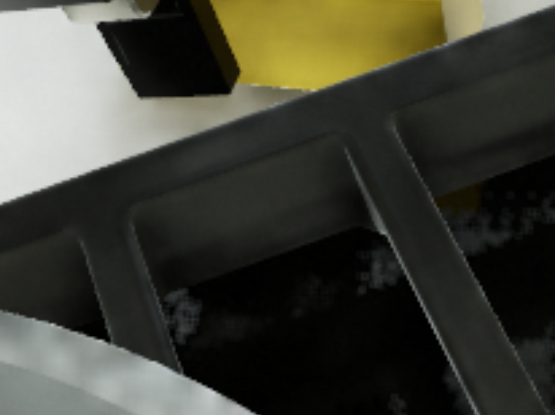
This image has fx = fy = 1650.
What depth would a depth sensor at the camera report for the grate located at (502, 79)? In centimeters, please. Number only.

30.1

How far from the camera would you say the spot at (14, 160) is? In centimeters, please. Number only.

36.3

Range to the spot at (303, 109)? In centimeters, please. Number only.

30.3

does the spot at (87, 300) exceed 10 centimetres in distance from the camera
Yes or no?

Yes.

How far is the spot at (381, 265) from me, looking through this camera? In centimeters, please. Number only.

32.7

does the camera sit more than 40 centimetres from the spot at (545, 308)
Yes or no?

No.

